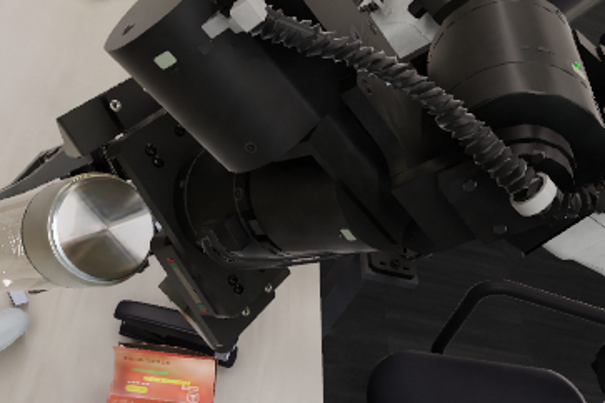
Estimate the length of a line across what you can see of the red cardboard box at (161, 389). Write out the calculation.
Actual size ~ 8.9 cm
Endpoints: (111, 381), (213, 399)
Size in the image = sqrt((213 - 111)**2 + (399 - 381)**2) = 104 px
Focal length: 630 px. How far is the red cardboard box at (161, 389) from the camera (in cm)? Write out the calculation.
Depth = focal length * actual size / size in the image = 630 * 8.9 / 104 = 53.9 cm
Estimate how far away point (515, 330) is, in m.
1.998
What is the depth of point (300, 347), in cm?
74.6
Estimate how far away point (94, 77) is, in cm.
88.2
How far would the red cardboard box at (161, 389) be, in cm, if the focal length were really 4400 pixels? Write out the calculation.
Depth = focal length * actual size / size in the image = 4400 * 8.9 / 104 = 376.5 cm
